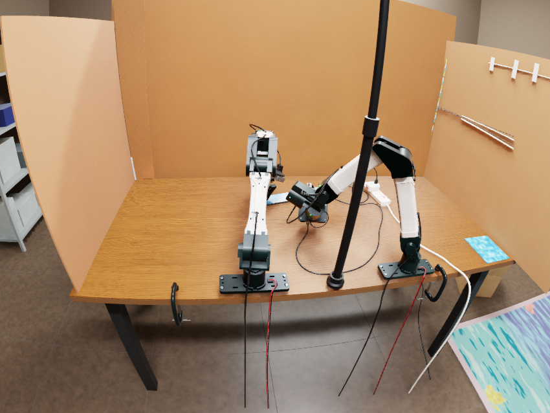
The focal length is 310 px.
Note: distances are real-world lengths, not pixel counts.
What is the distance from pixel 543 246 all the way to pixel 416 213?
2.027 ft

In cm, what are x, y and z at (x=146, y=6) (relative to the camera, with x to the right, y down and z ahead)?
(-56.2, -87.4, 110.0)

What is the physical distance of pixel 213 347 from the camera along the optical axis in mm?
1497

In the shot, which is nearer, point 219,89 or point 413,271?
point 413,271

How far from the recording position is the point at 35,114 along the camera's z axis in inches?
24.01

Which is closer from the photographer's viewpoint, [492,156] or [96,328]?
[492,156]

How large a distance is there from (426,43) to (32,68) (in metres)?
1.66

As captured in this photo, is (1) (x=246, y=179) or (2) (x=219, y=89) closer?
(2) (x=219, y=89)

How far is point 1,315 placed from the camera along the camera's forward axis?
1.38m

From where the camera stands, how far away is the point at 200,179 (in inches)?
59.90

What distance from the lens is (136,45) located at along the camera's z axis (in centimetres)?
117.6

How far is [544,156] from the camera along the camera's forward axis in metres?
0.86

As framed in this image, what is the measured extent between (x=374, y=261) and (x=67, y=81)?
1.17 m

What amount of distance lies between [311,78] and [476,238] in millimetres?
1042

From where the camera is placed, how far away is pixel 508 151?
41.10 inches

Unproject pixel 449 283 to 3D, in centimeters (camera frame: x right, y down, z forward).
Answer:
(124.7, 55.9, 196.2)

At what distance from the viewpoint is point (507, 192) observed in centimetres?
107.1
